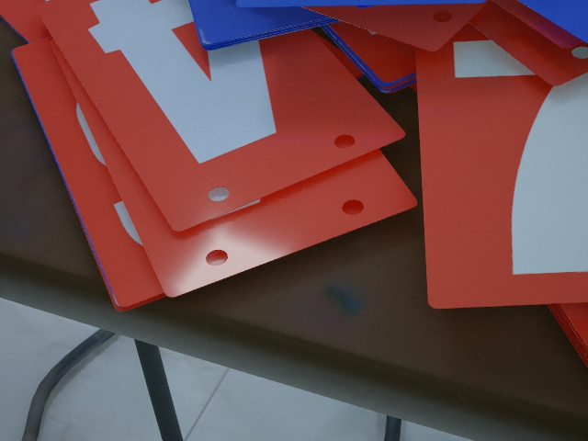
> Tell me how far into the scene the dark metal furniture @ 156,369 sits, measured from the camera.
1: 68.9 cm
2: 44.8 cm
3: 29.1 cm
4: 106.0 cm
4: 106.0 cm
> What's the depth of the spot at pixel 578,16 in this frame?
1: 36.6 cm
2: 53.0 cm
1: 36.6 cm
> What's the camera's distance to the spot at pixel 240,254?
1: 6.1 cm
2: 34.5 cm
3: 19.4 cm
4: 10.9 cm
2: 34.5 cm
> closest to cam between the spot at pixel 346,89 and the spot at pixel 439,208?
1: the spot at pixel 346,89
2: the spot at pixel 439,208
2: the spot at pixel 439,208
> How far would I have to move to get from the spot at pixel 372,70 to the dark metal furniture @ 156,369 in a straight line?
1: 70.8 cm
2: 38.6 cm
1: 70.8 cm
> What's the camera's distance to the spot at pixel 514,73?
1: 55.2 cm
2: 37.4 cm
2: 37.4 cm
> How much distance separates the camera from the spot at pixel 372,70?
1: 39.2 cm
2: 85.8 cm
1: 39.2 cm
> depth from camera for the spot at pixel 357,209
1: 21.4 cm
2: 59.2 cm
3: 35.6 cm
3: 35.6 cm
